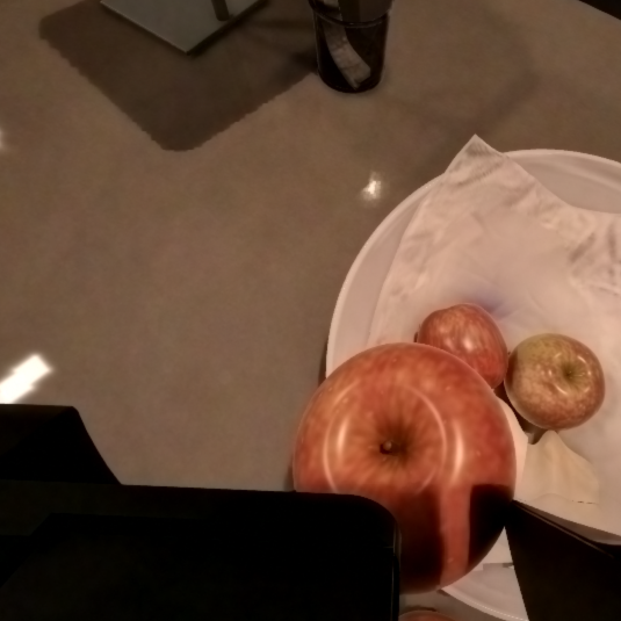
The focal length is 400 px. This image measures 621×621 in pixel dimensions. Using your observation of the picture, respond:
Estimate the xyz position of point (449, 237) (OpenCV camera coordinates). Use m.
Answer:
(0.126, -0.065, 0.321)

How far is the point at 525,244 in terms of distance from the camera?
0.32 m

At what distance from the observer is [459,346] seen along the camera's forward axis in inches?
11.64

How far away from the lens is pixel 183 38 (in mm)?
530

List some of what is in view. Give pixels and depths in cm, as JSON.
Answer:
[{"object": "red apple", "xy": [363, 414], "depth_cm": 14.4}, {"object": "white bowl", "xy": [585, 183], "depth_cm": 26.6}, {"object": "black cup", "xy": [360, 53], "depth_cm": 43.2}]

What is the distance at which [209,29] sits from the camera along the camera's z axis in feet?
1.75

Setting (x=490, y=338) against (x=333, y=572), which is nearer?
(x=333, y=572)

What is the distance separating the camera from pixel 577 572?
8.4cm

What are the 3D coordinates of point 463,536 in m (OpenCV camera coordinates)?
(0.049, 0.065, 0.123)

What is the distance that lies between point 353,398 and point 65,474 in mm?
98

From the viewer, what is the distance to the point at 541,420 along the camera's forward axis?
29.8 cm

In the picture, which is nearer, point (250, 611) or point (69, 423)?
point (250, 611)

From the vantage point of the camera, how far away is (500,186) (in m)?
0.29

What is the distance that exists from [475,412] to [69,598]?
0.390 feet

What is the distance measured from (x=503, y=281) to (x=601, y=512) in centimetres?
19.1

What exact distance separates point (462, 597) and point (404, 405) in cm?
19.8

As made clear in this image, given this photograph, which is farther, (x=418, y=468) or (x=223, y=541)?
(x=418, y=468)

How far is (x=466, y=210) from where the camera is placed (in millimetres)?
305
